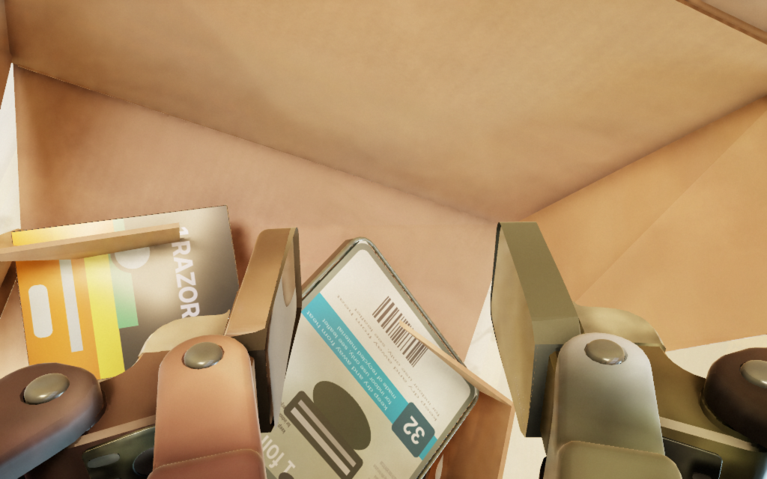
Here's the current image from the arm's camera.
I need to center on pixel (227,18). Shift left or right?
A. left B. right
A.
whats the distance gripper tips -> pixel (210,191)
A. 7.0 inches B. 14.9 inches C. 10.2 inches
C.
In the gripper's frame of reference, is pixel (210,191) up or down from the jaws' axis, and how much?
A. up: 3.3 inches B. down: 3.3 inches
B.
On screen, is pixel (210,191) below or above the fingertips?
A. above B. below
A.
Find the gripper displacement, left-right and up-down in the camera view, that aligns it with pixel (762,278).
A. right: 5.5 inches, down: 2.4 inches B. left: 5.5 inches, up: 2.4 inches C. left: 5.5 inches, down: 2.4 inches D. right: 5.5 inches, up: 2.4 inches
A.
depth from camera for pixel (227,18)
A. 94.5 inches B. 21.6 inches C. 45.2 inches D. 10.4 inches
D.
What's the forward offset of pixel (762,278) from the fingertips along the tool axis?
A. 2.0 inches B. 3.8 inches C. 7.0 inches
B.
